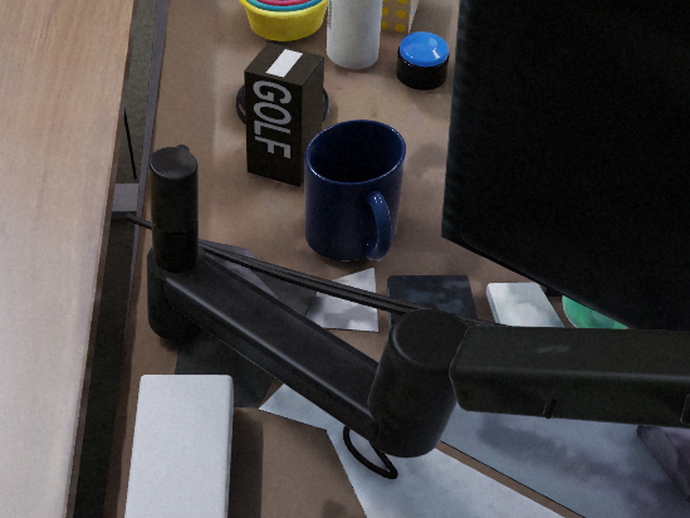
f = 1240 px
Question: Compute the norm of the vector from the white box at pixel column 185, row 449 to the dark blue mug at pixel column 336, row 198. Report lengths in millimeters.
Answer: I get 249 mm.

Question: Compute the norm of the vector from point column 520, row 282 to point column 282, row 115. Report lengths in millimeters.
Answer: I get 251 mm.

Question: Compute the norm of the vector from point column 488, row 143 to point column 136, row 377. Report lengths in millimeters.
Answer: I get 350 mm.

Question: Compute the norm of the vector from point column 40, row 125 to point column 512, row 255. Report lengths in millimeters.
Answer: I get 459 mm.

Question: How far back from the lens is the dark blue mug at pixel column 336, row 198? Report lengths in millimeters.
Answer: Its depth is about 1018 mm.

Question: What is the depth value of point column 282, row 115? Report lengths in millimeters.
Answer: It's roughly 1084 mm from the lens.

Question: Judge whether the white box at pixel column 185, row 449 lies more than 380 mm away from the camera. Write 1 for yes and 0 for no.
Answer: 1

